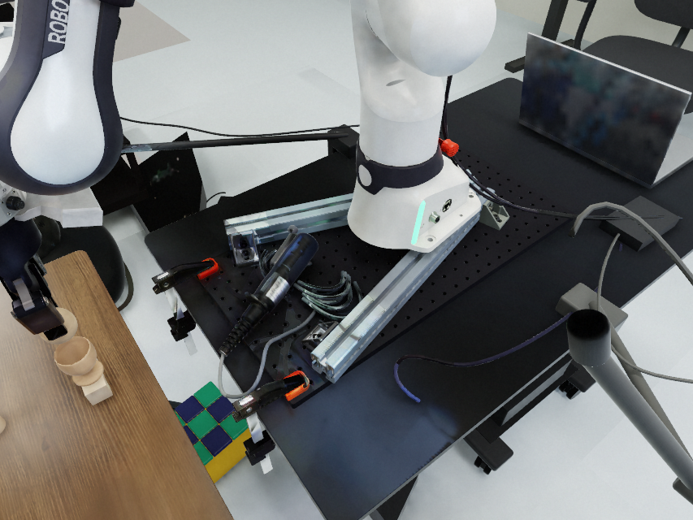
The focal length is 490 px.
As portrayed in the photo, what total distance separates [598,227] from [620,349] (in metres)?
0.319

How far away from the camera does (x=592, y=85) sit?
2.987 feet

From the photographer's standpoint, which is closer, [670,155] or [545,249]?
[545,249]

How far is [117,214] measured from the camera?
2006 mm

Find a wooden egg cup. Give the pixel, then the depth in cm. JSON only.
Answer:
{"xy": [69, 354], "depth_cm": 64.6}

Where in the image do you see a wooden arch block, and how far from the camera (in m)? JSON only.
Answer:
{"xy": [93, 396], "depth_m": 0.657}

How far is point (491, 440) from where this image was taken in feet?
4.104

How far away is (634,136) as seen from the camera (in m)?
0.909

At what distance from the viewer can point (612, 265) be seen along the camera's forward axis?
0.825 m

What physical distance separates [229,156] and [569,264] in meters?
1.814

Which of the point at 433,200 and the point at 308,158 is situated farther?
the point at 308,158

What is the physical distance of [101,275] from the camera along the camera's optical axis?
1.596m

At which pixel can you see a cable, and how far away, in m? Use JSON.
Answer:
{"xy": [519, 346], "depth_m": 0.647}

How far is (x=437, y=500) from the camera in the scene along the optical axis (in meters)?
1.257

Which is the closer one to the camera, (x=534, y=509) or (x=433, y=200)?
(x=433, y=200)

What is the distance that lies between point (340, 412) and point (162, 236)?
465 millimetres

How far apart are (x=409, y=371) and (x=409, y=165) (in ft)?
0.931

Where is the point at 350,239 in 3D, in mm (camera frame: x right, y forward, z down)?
(6, 849, -36)

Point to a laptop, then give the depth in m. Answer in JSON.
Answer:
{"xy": [616, 122], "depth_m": 0.921}

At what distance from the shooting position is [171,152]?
7.052ft

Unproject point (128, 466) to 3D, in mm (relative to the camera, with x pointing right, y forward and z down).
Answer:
(-277, 611, 263)
